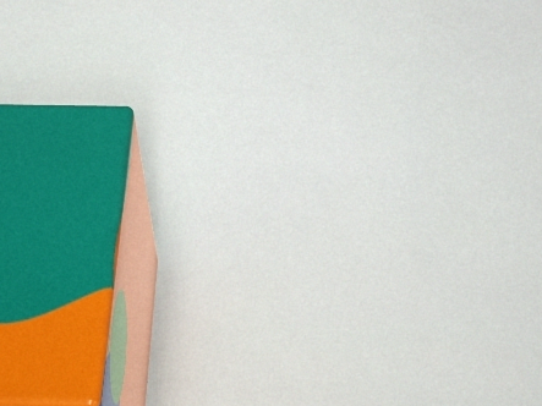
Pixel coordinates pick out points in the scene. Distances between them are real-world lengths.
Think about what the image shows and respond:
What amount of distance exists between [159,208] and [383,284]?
0.180 ft

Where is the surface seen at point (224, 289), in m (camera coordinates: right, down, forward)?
(-0.010, 0.019, 0.228)

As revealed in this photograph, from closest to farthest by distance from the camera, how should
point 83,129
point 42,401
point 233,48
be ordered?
point 42,401, point 83,129, point 233,48

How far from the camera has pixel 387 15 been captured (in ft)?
0.89

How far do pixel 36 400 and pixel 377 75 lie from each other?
140 millimetres

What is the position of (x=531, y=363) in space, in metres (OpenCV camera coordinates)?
(0.055, 0.034, 0.219)

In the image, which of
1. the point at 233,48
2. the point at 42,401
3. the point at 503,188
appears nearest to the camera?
the point at 42,401

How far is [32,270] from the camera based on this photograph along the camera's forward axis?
16.4 cm

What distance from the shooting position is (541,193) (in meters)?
0.24

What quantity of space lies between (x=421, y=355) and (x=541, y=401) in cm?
2.6

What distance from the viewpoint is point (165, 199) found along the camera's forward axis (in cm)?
24.0

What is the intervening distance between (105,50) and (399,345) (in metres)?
0.11

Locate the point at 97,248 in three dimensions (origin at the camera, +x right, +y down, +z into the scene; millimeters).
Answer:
(-29, 8, 166)

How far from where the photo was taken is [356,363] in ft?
0.72

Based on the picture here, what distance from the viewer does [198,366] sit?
0.714 ft

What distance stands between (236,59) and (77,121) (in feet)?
0.30

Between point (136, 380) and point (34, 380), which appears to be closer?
point (34, 380)

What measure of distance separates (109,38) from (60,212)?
108mm

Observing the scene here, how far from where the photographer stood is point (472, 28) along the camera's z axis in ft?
0.89

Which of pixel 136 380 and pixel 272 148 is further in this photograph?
pixel 272 148

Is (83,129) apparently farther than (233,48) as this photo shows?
No

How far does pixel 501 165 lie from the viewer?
0.808ft

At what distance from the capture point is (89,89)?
10.14 inches
